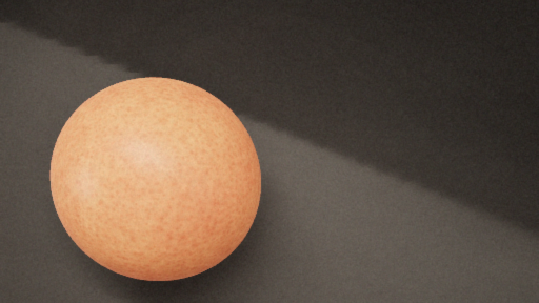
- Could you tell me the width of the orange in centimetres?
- To fit around the orange, the fingers should spread 7.2 cm.
